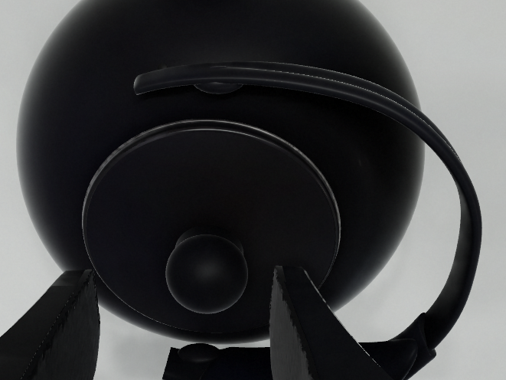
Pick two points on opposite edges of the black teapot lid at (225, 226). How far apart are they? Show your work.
Physical size ≈ 7.1 cm
Opposite edges: (82, 226), (340, 226)
Apparent size = 340 − 82 = 258 px
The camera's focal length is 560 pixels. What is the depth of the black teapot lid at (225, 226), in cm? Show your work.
Distance = focal length × physical size / apparent size = 560 × 7.1 / 258 = 15.4 cm
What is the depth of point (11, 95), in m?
0.231
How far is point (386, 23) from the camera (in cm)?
20.6
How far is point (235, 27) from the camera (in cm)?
13.7
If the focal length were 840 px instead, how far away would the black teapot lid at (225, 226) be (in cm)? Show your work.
Distance = focal length × physical size / apparent size = 840 × 7.1 / 258 = 23.1 cm
